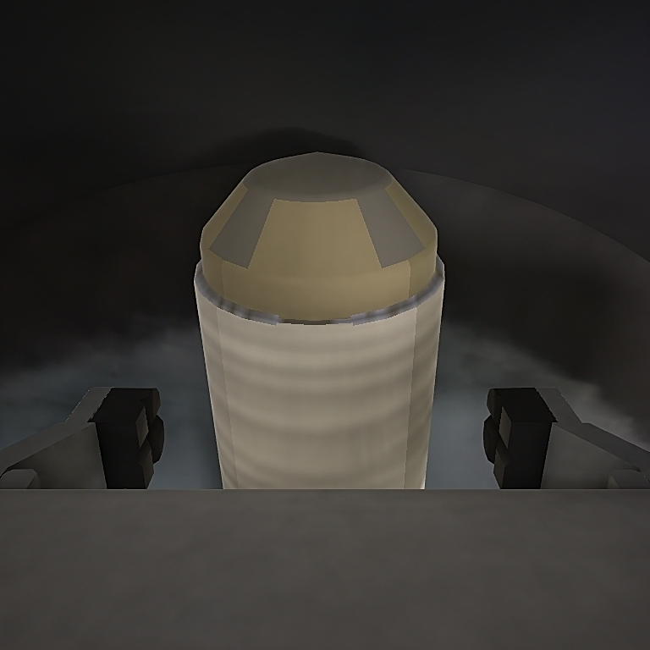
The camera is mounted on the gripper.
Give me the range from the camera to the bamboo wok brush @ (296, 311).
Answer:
~9.9 centimeters
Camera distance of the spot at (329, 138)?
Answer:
~12.3 centimeters
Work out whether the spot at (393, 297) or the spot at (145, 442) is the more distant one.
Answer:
the spot at (145, 442)
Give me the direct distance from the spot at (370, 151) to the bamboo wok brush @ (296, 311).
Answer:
~4.7 centimeters
